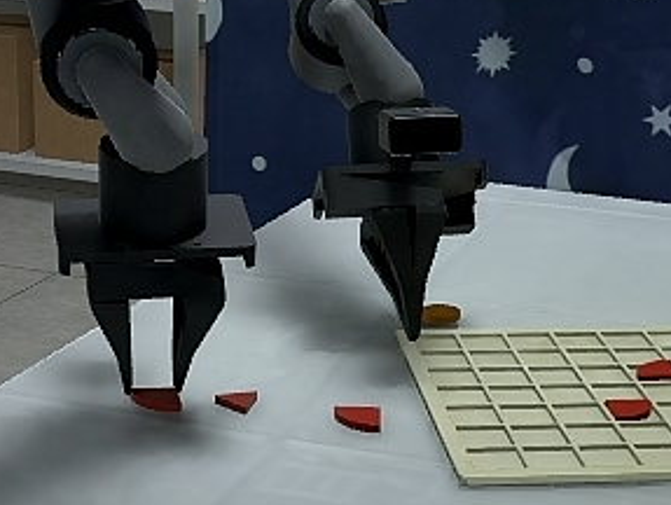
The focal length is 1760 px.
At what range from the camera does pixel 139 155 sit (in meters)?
0.873

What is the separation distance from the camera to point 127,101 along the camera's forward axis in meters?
0.850

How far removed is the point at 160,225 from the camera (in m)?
0.895

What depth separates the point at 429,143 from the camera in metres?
0.988

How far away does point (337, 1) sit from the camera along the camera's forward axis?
1076 millimetres

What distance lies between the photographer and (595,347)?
1066 mm

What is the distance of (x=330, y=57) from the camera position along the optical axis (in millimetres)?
1082

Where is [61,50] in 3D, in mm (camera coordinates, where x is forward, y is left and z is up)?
(846, 132, 98)

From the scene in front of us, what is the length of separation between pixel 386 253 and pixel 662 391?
7.08 inches

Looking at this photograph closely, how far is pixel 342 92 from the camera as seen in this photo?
1119 millimetres

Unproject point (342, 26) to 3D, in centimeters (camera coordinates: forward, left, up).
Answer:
(107.2, -0.4, 13.8)

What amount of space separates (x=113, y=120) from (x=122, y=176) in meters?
0.040

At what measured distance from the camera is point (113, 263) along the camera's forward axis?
35.19 inches

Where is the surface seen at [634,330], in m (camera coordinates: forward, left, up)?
(1.097, -0.185, -0.048)
